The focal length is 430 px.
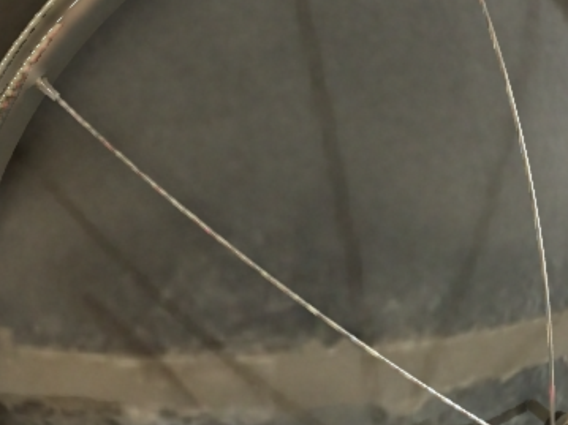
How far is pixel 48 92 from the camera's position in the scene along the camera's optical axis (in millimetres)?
150

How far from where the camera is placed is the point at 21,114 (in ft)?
0.49

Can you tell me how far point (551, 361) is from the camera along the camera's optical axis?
171 millimetres

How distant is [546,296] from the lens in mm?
169

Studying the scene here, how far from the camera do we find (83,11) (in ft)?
0.47

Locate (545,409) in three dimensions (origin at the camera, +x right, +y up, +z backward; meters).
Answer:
(0.151, -0.121, -0.207)

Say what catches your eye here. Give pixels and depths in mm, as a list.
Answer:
- spoked bicycle wheel (30, 68): 140 mm

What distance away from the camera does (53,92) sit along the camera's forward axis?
0.494 feet

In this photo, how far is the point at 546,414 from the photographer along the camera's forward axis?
0.665 ft

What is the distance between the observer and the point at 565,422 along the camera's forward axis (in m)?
0.17
